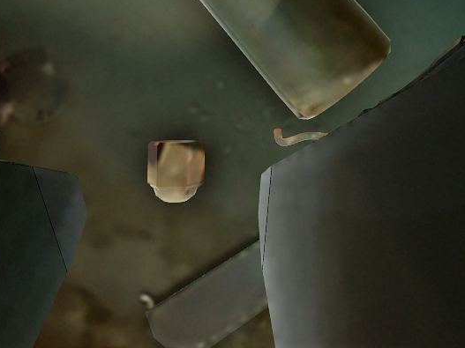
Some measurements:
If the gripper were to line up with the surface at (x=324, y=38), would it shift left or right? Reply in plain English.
Pretty sure it's right.

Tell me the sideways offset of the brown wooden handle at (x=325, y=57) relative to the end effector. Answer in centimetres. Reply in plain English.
Close to 3.9 centimetres to the right.

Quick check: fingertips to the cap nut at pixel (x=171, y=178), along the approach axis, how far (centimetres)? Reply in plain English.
I'd say 3.8 centimetres.

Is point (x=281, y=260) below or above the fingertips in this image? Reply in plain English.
In the image, point (x=281, y=260) is below the fingertips.

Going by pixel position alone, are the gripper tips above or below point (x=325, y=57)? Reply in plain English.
The gripper tips appear below point (x=325, y=57) in the picture.

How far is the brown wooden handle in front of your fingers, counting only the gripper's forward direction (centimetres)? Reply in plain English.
3.9 centimetres or so.

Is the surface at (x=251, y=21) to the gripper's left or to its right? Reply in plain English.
It's right for the surface at (x=251, y=21).

